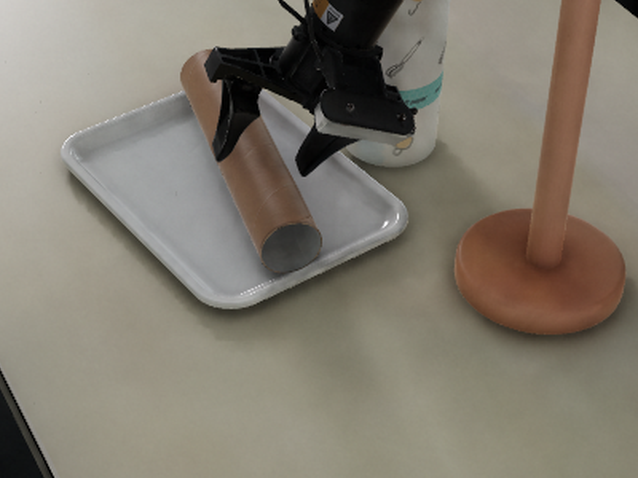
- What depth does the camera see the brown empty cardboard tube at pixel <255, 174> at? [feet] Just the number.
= 4.1
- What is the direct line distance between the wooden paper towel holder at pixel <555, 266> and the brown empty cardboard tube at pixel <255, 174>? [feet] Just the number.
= 0.8
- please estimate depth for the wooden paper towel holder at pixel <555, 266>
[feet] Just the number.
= 4.0
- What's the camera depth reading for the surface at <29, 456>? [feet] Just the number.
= 6.8
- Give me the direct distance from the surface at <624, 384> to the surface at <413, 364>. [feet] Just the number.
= 0.5
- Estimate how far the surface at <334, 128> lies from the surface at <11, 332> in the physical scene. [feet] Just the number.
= 0.9
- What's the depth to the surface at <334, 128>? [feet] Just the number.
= 3.8
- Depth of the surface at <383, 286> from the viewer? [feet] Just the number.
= 4.0
